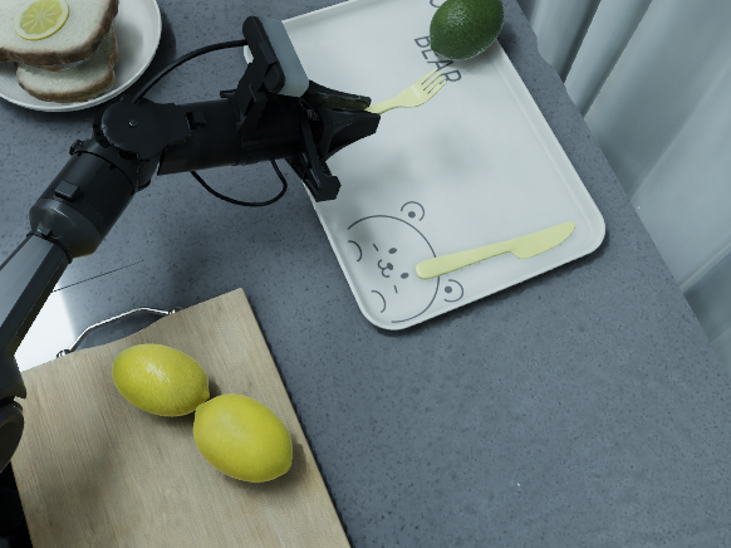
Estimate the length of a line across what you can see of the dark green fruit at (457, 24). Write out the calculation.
Physical size: about 7.7 cm
Endpoints: (429, 24), (503, 24)
Size in pixels = 503 - 429 = 74 px
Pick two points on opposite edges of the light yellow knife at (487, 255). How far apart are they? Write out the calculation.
Physical size: about 16.0 cm
Endpoints: (417, 275), (570, 234)
Size in pixels = sqrt((570 - 417)^2 + (275 - 234)^2) = 158 px
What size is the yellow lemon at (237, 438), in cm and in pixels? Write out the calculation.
Physical size: about 7.7 cm
Endpoints: (193, 438), (289, 438)
Size in pixels = 289 - 193 = 96 px
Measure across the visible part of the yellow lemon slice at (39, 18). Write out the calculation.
Physical size: about 5.8 cm
Endpoints: (17, 33), (66, 1)
Size in pixels = sqrt((66 - 17)^2 + (33 - 1)^2) = 59 px
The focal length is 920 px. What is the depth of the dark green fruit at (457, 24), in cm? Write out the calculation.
Distance = focal length * physical size / size in pixels = 920 * 7.7 / 74 = 95.7 cm
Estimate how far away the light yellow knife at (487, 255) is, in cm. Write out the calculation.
Distance = focal length * physical size / size in pixels = 920 * 16.0 / 158 = 93.2 cm
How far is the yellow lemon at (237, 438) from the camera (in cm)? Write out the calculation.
Distance = focal length * physical size / size in pixels = 920 * 7.7 / 96 = 73.8 cm
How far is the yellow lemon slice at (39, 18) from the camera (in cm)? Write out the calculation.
Distance = focal length * physical size / size in pixels = 920 * 5.8 / 59 = 90.4 cm
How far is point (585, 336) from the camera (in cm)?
86.8
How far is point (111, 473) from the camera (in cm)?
77.1
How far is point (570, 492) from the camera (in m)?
0.80
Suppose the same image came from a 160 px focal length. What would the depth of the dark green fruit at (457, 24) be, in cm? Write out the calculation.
Distance = focal length * physical size / size in pixels = 160 * 7.7 / 74 = 16.6 cm
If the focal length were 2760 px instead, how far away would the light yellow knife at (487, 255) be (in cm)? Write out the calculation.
Distance = focal length * physical size / size in pixels = 2760 * 16.0 / 158 = 279.5 cm
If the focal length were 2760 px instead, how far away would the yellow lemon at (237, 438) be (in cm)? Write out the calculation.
Distance = focal length * physical size / size in pixels = 2760 * 7.7 / 96 = 221.4 cm
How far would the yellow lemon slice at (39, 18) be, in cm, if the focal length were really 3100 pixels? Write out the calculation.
Distance = focal length * physical size / size in pixels = 3100 * 5.8 / 59 = 304.7 cm
